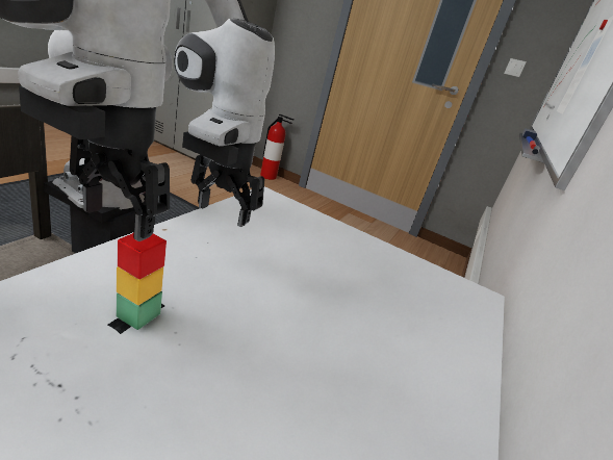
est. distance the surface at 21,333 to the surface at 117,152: 0.309 metres
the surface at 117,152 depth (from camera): 0.408 metres
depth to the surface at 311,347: 0.618 metres
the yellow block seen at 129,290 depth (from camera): 0.534 metres
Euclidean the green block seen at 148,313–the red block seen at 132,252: 0.117 metres
